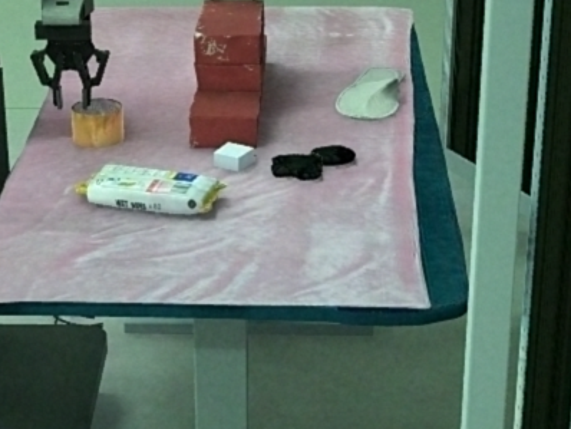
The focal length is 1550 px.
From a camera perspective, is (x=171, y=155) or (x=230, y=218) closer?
(x=230, y=218)

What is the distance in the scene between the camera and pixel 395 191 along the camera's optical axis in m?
2.470

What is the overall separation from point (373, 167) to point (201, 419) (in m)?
0.517

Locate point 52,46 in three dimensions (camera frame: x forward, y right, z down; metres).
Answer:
(2.594, -0.392, -0.282)

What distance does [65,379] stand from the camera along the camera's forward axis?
9.935 feet

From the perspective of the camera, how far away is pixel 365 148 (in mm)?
2636

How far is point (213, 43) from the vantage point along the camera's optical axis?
2.691 metres

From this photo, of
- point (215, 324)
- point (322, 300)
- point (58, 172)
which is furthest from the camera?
point (58, 172)

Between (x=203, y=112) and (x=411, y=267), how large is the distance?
577mm

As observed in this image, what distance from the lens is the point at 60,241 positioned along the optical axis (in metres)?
2.293

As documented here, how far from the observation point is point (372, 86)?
284.0 centimetres

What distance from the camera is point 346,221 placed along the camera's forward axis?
93.07 inches

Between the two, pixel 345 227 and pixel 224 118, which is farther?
pixel 224 118

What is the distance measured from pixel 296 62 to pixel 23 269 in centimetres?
100.3

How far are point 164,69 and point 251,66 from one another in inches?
13.89

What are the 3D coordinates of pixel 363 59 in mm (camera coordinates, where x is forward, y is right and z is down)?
(3066, 153, -305)

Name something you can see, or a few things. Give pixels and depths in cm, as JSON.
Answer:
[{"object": "slipper", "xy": [373, 105], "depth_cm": 278.3}, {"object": "tape roll", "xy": [95, 131], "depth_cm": 262.3}, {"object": "red brick", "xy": [227, 43], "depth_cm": 268.9}]

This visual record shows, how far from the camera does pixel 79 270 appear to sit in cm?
220.6
